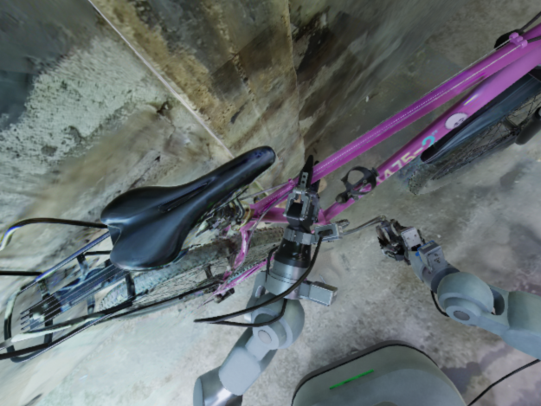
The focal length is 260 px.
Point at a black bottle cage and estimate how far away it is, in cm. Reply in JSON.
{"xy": [343, 196], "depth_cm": 73.0}
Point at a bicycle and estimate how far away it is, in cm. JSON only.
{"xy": [166, 247], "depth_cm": 35.0}
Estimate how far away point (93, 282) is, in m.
0.461
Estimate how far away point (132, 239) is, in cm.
34.3
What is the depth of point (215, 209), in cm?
37.0
